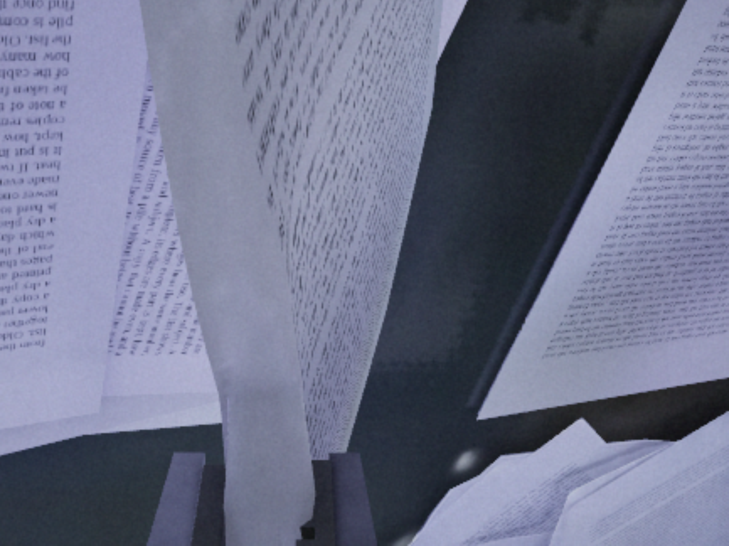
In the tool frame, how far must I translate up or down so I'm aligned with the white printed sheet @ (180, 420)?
Down: 13.3 centimetres
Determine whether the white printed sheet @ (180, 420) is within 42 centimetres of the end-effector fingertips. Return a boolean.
True
